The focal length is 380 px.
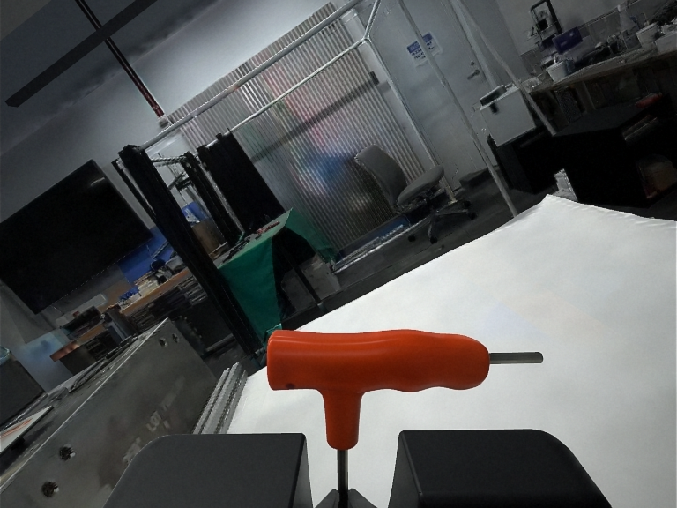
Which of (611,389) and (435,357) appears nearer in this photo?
(435,357)

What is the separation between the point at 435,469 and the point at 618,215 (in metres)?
0.604

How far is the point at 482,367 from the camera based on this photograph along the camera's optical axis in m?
0.122

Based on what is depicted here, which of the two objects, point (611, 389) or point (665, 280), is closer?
point (611, 389)

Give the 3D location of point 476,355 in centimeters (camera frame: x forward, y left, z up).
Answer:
(12.3, -4.4, -3.2)

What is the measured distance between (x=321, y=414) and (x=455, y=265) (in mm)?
348

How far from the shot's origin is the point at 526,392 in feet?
1.227

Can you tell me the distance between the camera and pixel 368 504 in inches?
4.26

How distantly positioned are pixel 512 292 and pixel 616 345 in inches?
6.79

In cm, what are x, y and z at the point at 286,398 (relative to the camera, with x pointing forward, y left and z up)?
(63.0, 8.4, -23.6)

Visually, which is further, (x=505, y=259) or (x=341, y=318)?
(x=341, y=318)

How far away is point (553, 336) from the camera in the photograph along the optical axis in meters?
0.417

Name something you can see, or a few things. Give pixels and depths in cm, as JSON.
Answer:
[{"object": "written notepad", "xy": [12, 439], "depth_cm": 45.5}]

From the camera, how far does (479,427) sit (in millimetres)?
370

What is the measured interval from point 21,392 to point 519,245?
0.802m

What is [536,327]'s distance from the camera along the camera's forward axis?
1.454ft

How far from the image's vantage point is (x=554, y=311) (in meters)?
0.448

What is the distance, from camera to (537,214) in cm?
68.6
